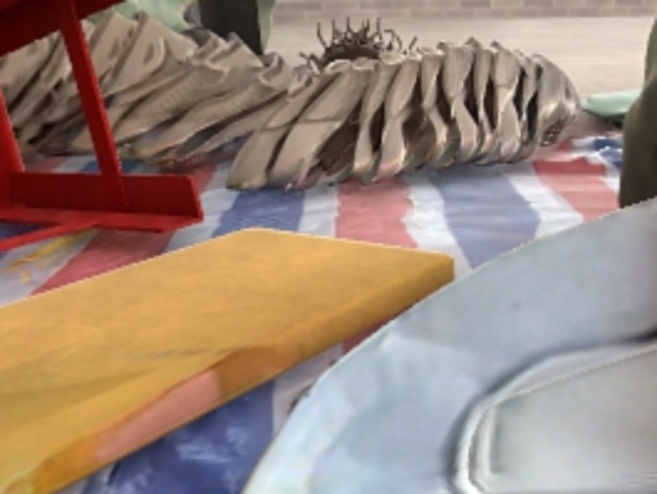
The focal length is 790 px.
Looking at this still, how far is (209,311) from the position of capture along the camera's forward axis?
585mm

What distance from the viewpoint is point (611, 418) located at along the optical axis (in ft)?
0.90

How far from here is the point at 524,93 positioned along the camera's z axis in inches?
40.82

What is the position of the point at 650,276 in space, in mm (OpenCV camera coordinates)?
(130, 13, 301)

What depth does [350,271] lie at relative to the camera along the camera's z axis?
0.63 metres

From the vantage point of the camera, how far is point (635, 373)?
0.28m

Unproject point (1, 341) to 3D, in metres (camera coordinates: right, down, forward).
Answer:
(-0.190, 0.057, 0.578)

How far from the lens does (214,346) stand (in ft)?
1.73

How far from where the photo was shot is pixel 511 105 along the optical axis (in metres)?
1.00

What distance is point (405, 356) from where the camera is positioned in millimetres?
332

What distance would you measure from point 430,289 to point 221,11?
2.531 ft

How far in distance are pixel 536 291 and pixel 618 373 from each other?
49 millimetres

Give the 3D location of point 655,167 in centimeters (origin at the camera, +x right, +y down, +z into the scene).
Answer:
(20.6, -5.0, 46.6)

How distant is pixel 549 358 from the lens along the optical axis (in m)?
0.30
